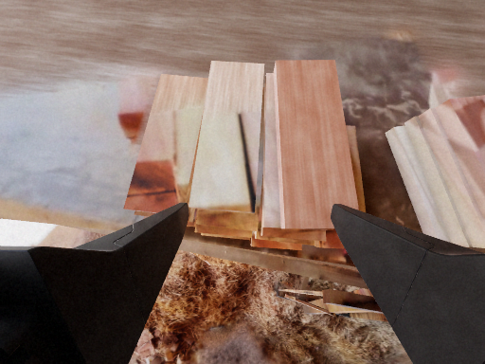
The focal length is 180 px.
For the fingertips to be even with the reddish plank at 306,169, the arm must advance 0.082 metres.
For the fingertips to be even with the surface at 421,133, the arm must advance 0.195 metres.
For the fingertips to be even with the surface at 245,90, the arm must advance 0.163 metres.
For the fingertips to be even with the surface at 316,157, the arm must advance 0.089 metres.
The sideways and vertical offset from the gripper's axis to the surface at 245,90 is 0.007 metres left and 0.084 metres up.
